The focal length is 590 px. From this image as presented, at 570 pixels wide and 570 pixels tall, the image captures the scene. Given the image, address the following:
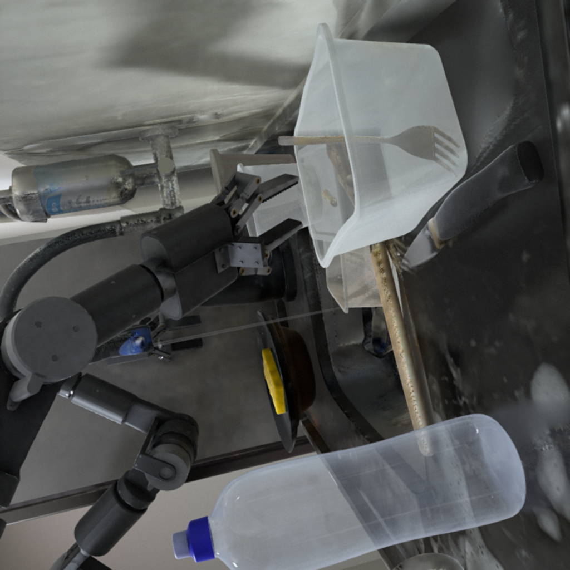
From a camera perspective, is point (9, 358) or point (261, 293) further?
point (261, 293)

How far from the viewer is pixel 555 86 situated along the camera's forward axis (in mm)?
253

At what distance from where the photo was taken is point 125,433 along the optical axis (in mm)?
1244

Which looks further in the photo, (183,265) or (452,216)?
(183,265)

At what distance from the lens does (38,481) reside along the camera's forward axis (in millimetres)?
1220

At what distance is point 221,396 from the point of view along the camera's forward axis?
1.273m

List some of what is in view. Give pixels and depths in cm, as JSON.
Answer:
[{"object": "translucent bottle", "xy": [360, 500], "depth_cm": 36.0}, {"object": "flexible tap spout", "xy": [6, 307], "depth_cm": 75.3}, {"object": "wall tap", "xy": [101, 180], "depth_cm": 67.7}, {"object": "translucent food box", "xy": [402, 142], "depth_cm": 35.8}, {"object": "dark handled knife", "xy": [499, 183], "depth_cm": 32.0}]

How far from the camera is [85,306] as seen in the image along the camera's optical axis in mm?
478

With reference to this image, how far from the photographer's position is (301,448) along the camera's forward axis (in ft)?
4.288

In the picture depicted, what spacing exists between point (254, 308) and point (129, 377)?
0.300 m

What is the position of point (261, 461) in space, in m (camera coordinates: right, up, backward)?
(-0.052, -0.388, -1.293)

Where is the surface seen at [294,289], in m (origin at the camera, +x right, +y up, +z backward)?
(0.018, -0.008, -1.066)

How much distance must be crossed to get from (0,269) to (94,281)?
7.14 inches

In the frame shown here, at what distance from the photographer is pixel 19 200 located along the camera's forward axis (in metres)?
0.663

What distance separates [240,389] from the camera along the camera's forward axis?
1279mm

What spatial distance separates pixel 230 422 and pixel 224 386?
8.1 cm

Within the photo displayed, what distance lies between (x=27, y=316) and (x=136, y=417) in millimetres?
766

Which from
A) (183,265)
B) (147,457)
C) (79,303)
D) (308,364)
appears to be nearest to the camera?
(79,303)
